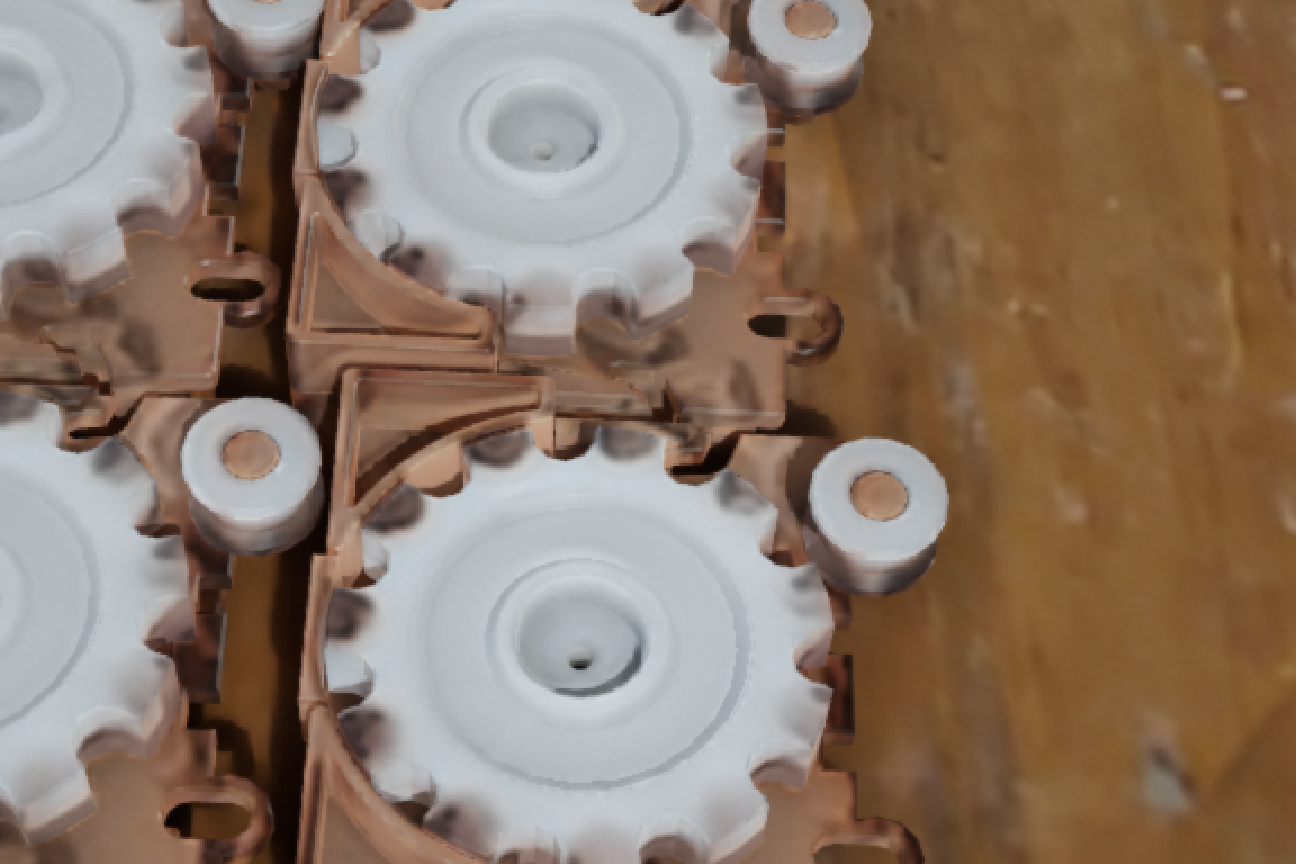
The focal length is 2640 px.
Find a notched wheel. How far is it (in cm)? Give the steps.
Location: (451, 145)
Edge pixels: (374, 15), (730, 274)
Apparent span = sqrt((730 - 374)^2 + (274 - 15)^2) = 440 px
Actual span: about 4.7 cm
Distance = focal length * actual span / apparent span = 2640 * 4.7 / 440 = 28.2 cm
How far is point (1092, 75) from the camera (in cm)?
31.5
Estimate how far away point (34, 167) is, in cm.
26.7
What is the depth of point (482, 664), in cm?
23.8
